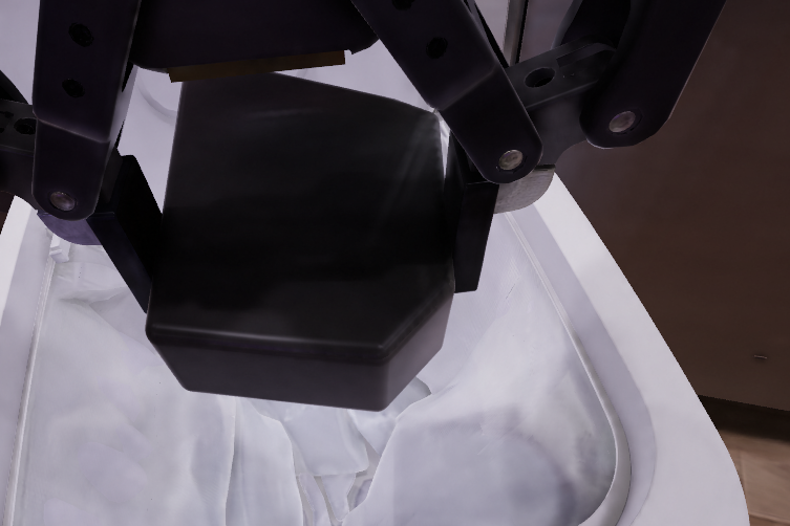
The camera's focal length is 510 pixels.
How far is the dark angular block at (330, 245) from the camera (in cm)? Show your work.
Actual span ~ 7.6 cm
Endpoints: (160, 221), (453, 264)
Span in pixels = sqrt((453 - 160)**2 + (264 - 221)**2) = 296 px
Depth = focal length * actual span / span in pixels = 510 * 7.6 / 296 = 13.1 cm
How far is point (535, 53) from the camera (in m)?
0.38
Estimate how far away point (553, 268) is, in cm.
24.1
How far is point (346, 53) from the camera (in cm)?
30.6
